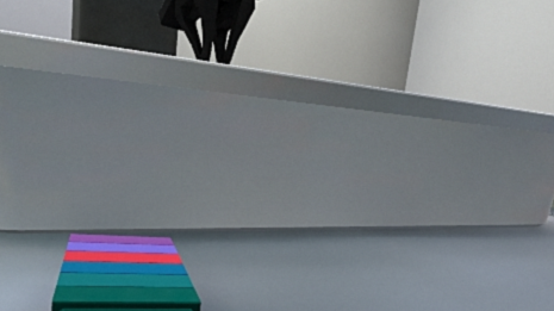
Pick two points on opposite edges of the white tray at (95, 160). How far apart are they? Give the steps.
True size: about 8.1 cm
Opposite edges: (236, 230), (260, 69)
Size in pixels = sqrt((260 - 236)^2 + (230 - 69)^2) = 163 px
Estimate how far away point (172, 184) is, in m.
0.235
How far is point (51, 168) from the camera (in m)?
0.209
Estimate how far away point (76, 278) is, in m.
0.119
